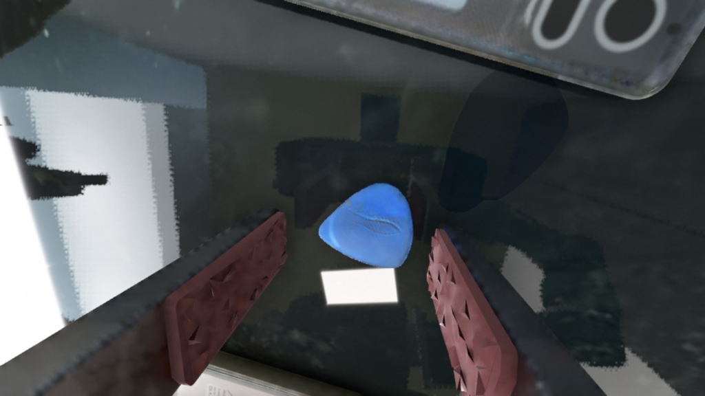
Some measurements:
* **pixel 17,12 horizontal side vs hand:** left
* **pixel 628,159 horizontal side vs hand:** right
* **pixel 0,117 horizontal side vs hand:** left
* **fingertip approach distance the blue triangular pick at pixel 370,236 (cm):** 1.0
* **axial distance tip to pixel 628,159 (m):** 0.013
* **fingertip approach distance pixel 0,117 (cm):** 1.4
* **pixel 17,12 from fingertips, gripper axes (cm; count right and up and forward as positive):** [-11.6, 7.1, 1.4]
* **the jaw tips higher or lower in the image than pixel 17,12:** lower
